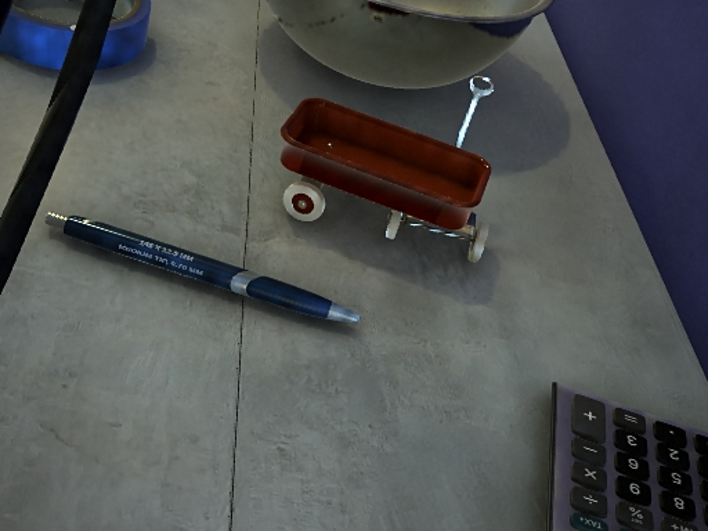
<question>I'd like the distance from the camera to the spot at pixel [73, 6]. Measure in centimeters. Round it. Answer in a sentence.</question>
<answer>The camera is 61 cm from the spot at pixel [73, 6].</answer>
<question>How far do you reckon the red toy wagon at [380, 155] is from the dark blue pen at [273, 289] in centimeters? Round it. Answer in a sentence.</question>
<answer>It's about 11 cm.</answer>
<question>Is the dark blue pen at [273, 289] located more distant from the camera compared to the red toy wagon at [380, 155]? Reply YES or NO.</question>
<answer>NO</answer>
<question>Quick one: depth of the spot at pixel [238, 215] in centimeters? Round it. Tell me briefly.</question>
<answer>49 cm or so.</answer>
<question>Find the distance between the spot at pixel [73, 6] and the spot at pixel [238, 215]. Measure in centimeters. Round it. Answer in a sentence.</question>
<answer>That's roughly 21 cm.</answer>
<question>What's the distance from my viewpoint to the spot at pixel [452, 288] in centimeters? Round it. Tell me briefly.</question>
<answer>Estimated at 48 cm.</answer>
